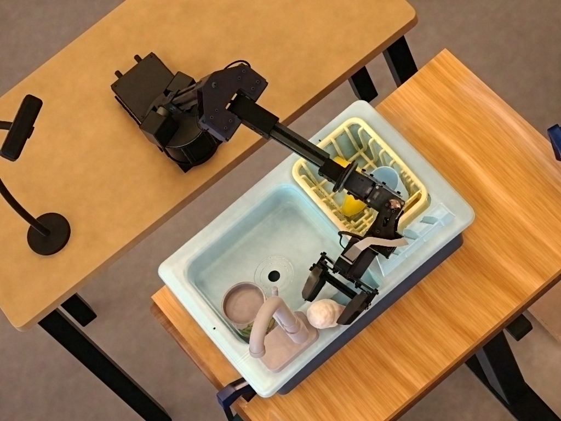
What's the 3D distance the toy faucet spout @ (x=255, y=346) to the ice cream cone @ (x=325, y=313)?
approximately 14 centimeters
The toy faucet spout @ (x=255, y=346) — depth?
approximately 212 centimeters
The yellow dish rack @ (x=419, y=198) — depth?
approximately 234 centimeters
